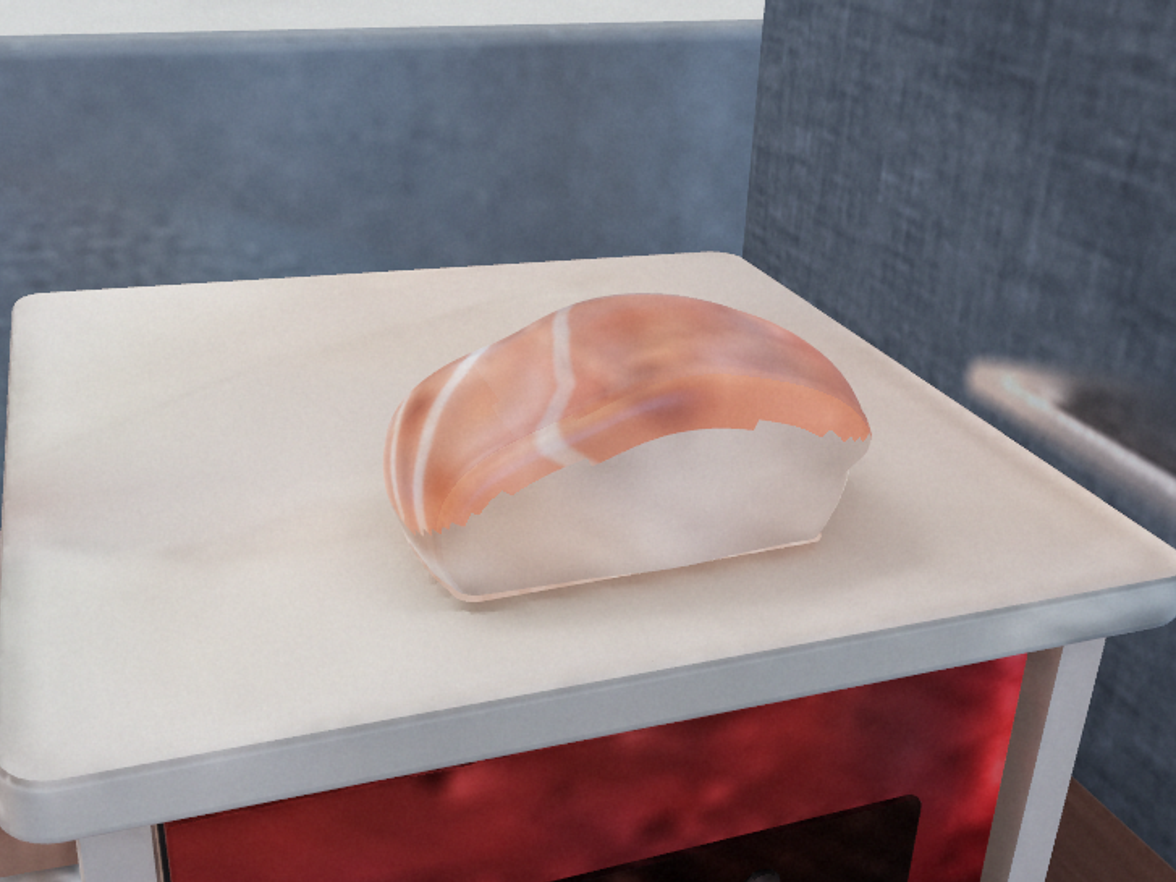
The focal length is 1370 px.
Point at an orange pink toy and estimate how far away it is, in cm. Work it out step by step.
Position in the image: (617, 465)
Endpoints: (383, 478), (853, 393)
Span in the image = √((853 − 383)² + (478 − 393)²) = 478 px
Real span ≈ 5.8 cm
Distance = focal length × real span ÷ span in the image = 1370 × 5.8 ÷ 478 = 16.6 cm
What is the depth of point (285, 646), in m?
0.151
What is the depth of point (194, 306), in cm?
24.7
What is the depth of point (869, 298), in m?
0.364
